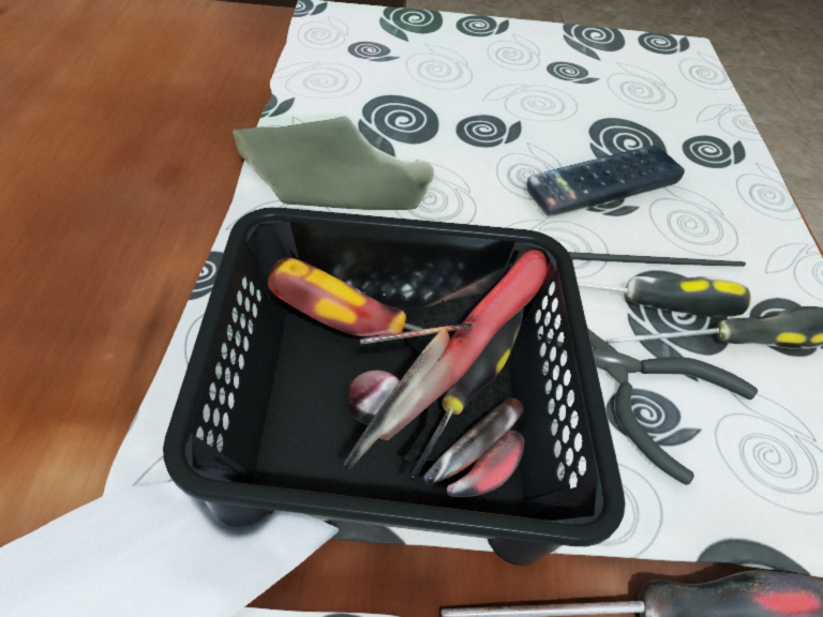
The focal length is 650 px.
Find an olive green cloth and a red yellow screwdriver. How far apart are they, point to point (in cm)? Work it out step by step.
Olive green cloth: at (334, 167), depth ≈ 51.6 cm
Red yellow screwdriver: at (317, 303), depth ≈ 36.6 cm
Gap across the image ≈ 10.9 cm
Depth gap = 51.6 − 36.6 = 15.0 cm
Total distance = √(gap across the image² + depth gap²) = √(10.9² + 15.0²) = 18.5 cm
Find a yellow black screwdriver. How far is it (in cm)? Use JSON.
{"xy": [708, 302], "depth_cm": 42.0}
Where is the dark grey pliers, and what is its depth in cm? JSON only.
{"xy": [672, 467], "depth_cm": 35.0}
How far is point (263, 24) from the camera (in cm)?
67.4
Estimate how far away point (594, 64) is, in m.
0.662
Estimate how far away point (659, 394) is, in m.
0.393
